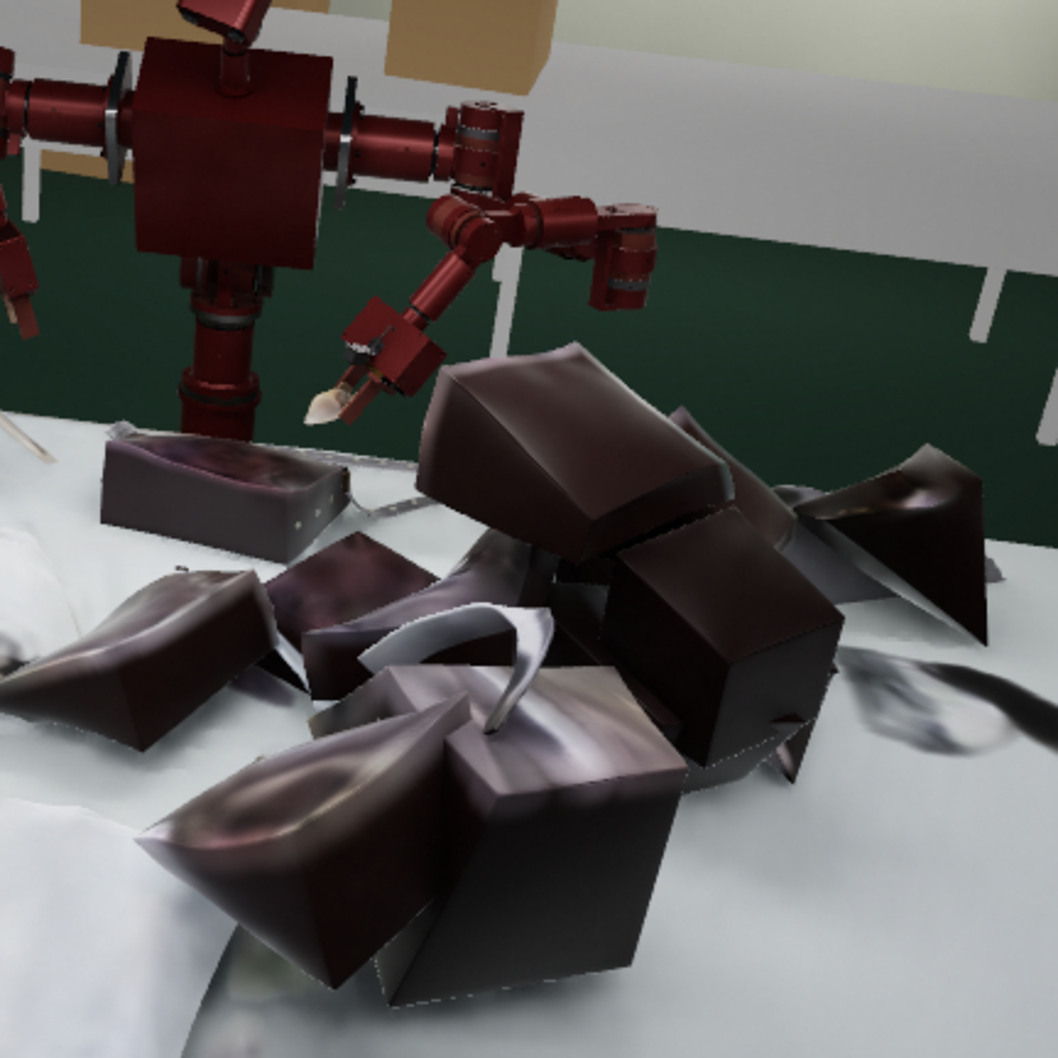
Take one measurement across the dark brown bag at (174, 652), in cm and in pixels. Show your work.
True span ≈ 31.5 cm
Opposite edges: (12, 714), (273, 615)
Apparent span = √((273 - 12)² + (714 - 615)²) = 279 px
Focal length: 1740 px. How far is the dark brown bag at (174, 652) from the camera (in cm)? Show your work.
Depth = focal length × true span / apparent span = 1740 × 31.5 / 279 = 196.5 cm
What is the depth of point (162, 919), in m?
1.555
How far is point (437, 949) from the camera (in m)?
1.510
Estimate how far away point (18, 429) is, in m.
2.616
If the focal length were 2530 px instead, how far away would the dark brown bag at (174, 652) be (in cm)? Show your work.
Depth = focal length × true span / apparent span = 2530 × 31.5 / 279 = 285.6 cm
